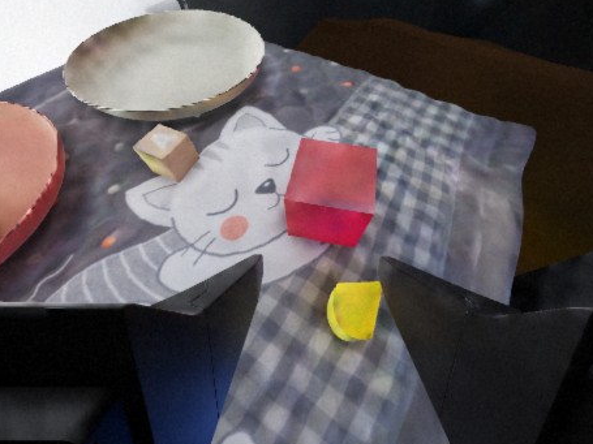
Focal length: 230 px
* **camera depth of the small wooden block at (181,154):** 7 inches
* **depth at the red cube at (332,177):** 5 inches
* **measured depth of the white plate at (190,54):** 11 inches
* **the small yellow block at (353,315) depth estimate:** 5 inches
* **depth reading for the spot at (359,137):** 8 inches
